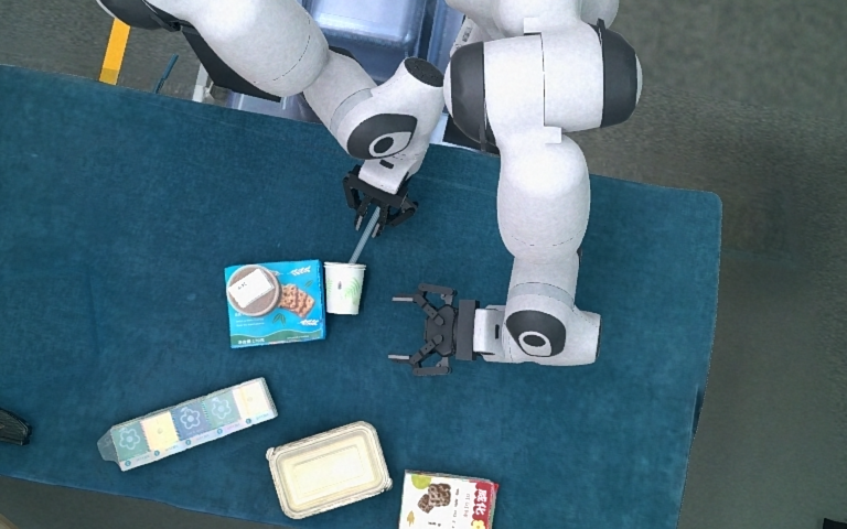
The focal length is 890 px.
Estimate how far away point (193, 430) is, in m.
1.47
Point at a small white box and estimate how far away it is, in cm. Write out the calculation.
Location: (242, 292)
Edge pixels: (234, 298), (267, 277)
Apparent span = √((267 - 234)² + (298 - 277)²) = 39 px
Actual span ≈ 6.1 cm
Distance from the camera = focal length · actual span / apparent span = 890 · 6.1 / 39 = 139.2 cm
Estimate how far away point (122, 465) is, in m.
1.46
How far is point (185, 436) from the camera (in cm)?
147.2
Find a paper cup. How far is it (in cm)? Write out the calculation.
Location: (340, 300)
Edge pixels: (326, 289), (361, 291)
Apparent span = √((361 - 326)² + (291 - 289)²) = 35 px
Actual span ≈ 5.9 cm
Distance from the camera = focal length · actual span / apparent span = 890 · 5.9 / 35 = 150.0 cm
